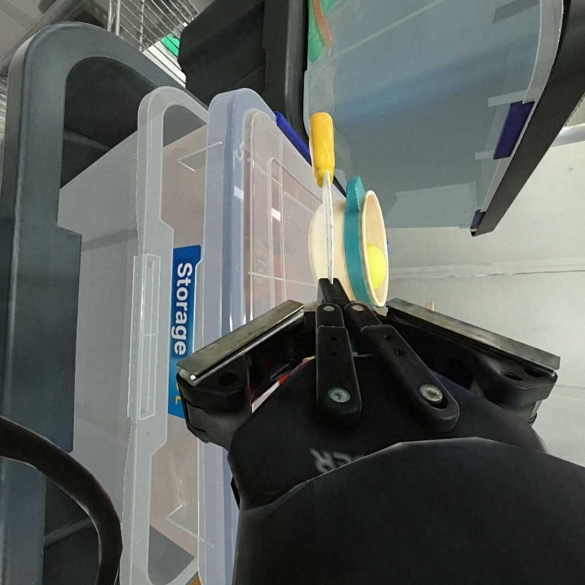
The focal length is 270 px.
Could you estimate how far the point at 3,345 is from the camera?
136mm

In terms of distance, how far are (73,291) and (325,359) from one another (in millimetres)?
158

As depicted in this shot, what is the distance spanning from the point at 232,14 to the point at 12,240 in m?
0.560

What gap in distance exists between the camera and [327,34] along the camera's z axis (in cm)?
37.3

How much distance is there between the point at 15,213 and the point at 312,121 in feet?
0.590

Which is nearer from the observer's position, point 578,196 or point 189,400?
point 189,400

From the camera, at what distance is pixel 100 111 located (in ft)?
0.772

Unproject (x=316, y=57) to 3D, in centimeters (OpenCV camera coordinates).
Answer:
(3.3, -32.8, 38.3)

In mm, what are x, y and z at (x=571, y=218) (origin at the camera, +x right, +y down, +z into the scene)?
(1019, -271, 1001)

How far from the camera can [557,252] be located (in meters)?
1.015

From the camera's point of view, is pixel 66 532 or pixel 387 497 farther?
pixel 66 532

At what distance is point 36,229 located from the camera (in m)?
0.146

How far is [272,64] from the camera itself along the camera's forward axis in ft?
1.231

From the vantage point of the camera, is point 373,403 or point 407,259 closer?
point 373,403

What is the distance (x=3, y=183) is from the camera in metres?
0.147

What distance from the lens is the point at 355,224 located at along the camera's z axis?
0.815 feet

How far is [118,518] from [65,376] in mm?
116

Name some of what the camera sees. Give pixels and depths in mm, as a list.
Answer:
- dark lid [529, 151]: 352 mm
- utensil [319, 152]: 184 mm
